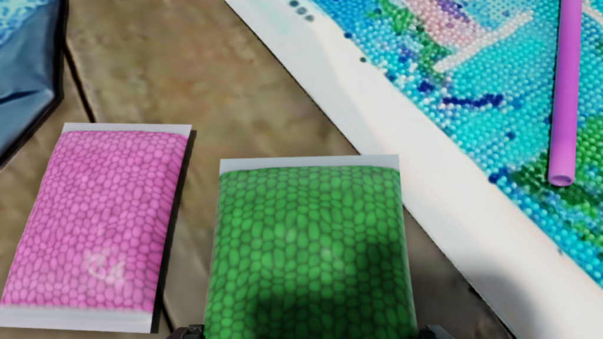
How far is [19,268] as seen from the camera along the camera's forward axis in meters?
0.132

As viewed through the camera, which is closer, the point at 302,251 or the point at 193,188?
the point at 302,251

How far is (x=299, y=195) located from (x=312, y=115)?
0.071 meters

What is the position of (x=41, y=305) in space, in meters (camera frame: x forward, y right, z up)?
(0.130, -0.073, -0.038)

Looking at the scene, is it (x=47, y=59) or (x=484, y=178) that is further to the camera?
(x=47, y=59)

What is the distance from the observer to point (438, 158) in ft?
0.505

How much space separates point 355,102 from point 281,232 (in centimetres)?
8.3

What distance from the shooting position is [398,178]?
0.114 metres

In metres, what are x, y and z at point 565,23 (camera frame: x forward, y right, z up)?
(0.173, 0.098, 0.054)

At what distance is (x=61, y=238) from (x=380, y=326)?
0.096 meters

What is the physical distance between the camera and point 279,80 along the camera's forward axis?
17.7cm

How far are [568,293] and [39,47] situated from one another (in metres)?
0.204

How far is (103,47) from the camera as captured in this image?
19.0cm

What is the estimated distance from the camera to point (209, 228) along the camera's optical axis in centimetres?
14.8

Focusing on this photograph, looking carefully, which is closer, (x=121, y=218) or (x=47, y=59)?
(x=121, y=218)

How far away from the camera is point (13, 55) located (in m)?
0.178

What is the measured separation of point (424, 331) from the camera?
0.085 m
